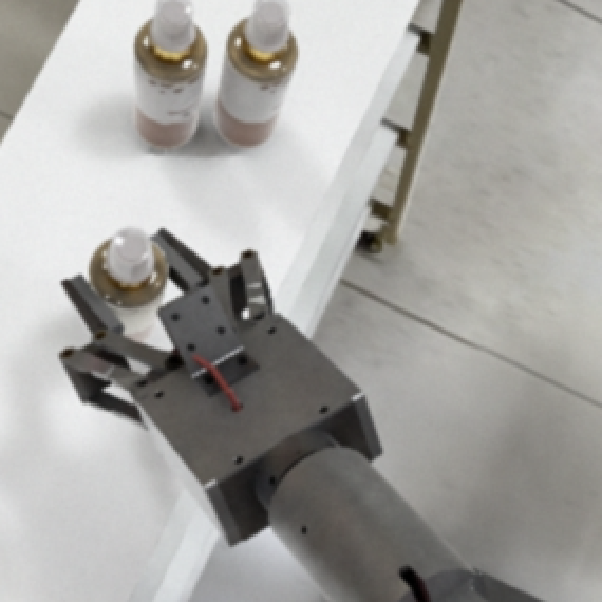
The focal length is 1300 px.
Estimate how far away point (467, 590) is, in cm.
48.8
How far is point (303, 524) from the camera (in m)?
0.52
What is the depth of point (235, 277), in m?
0.67
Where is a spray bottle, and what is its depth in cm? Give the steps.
Location: (176, 79)
Edge pixels: (133, 80), (202, 87)
Size in the image = √((202 - 133)² + (87 - 80)²) = 69 px
Actual size ≈ 4.0 cm
Distance = focal length · actual size / size in the image = 1300 · 4.0 / 69 = 75.4 cm
